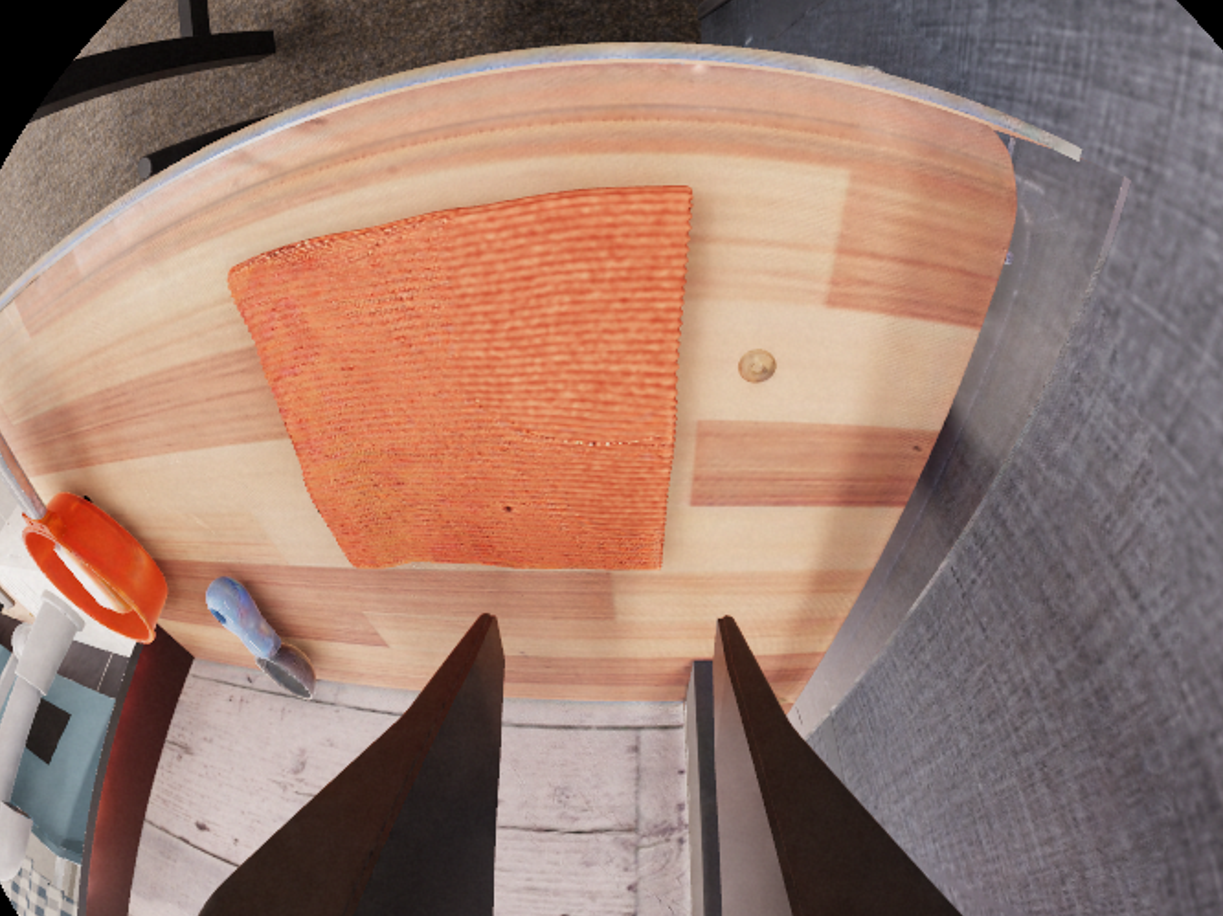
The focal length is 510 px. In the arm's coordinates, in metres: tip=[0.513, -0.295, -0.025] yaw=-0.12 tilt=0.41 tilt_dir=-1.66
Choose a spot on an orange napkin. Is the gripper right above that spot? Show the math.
Orange napkin: pixel (482, 395)
Spot straight below the gripper: (614, 470)
Gap right in the picture ≈ -0.029 m
Gap up in the picture ≈ 0.023 m
Picture right, in the arm's axes = (cos(yaw), sin(yaw)) = (cos(-0.12), sin(-0.12)) = (0.993, -0.120)
Picture up, in the arm's axes = (-sin(yaw), cos(yaw)) = (0.120, 0.993)
Move = gap right × picture right + gap up × picture up = -0.029 × (0.993, -0.120) + 0.023 × (0.120, 0.993) = (-0.026, 0.026) m
Target = tip + move = (0.513, -0.295) + (-0.026, 0.026) = (0.487, -0.269) m
Distance to move = √((-0.026)² + 0.026²) = 0.037 m
Lined up (within 0.02 m)? 0.037 ≥ 0.02, so no
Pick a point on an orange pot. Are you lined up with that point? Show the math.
Orange pot: pixel (120, 553)
Spot straight below the gripper: (614, 470)
Gap right in the picture ≈ -0.222 m
Gap up in the picture ≈ -0.027 m
Picture right, in the arm's axes = (cos(yaw), sin(yaw)) = (cos(-0.12), sin(-0.12)) = (0.993, -0.120)
Picture up, in the arm's axes = (-sin(yaw), cos(yaw)) = (0.120, 0.993)
Move = gap right × picture right + gap up × picture up = -0.222 × (0.993, -0.120) + (-0.027) × (0.120, 0.993) = (-0.224, 0.000) m
Target = tip + move = (0.513, -0.295) + (-0.224, 0.000) = (0.289, -0.295) m
Distance to move = √((-0.224)² + 0.000²) = 0.224 m
Lined up (within 0.02 m)? 0.224 ≥ 0.02, so no
